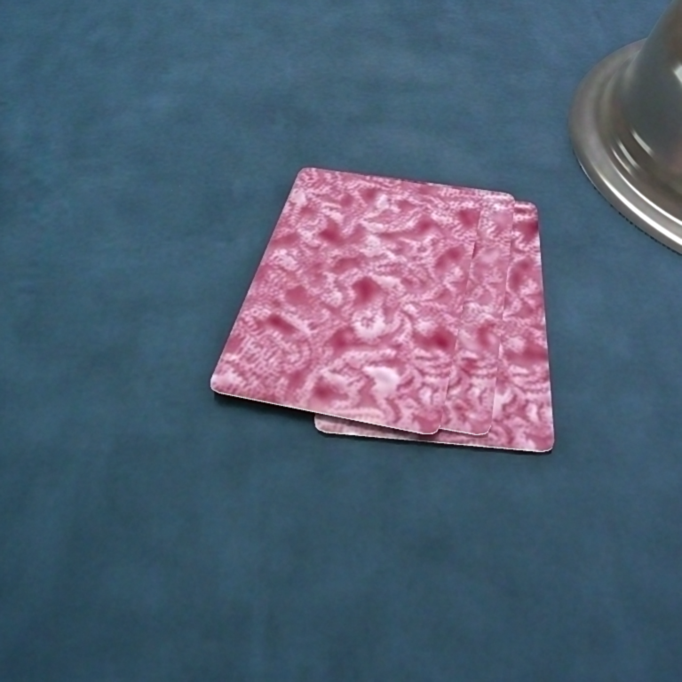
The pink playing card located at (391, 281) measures 5.7 cm across.
